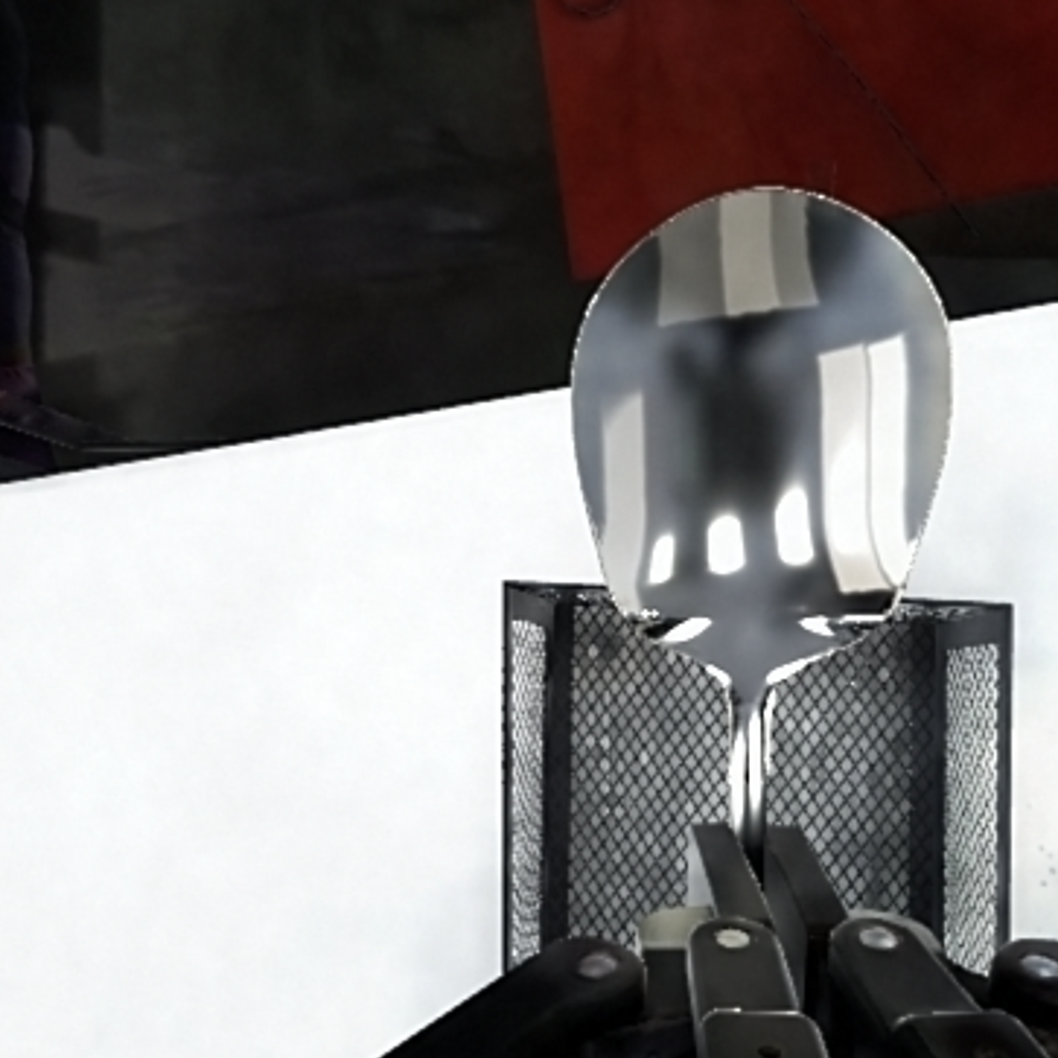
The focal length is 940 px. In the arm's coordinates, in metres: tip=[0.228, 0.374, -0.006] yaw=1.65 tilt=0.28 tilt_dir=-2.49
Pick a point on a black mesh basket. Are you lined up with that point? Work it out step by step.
Black mesh basket: at (520, 607)
Going straight down, the gripper lands at: (733, 801)
Error right in the image ≈ -0.048 m
Error up in the image ≈ 0.049 m
Image right, in the arm's axes = (cos(yaw), sin(yaw)) = (cos(1.65), sin(1.65)) = (-0.079, 0.997)
Image up, in the arm's axes = (-sin(yaw), cos(yaw)) = (-0.997, -0.079)
Move = error right · image right + error up · image up = -0.048 · (-0.079, 0.997) + 0.049 · (-0.997, -0.079) = (-0.045, -0.052) m
New position = tip + move = (0.228, 0.374) + (-0.045, -0.052) = (0.183, 0.322) m
Distance to move = √((-0.045)² + (-0.052)²) = 0.069 m
Lined up (within 0.02 m)? 0.069 ≥ 0.02, so no
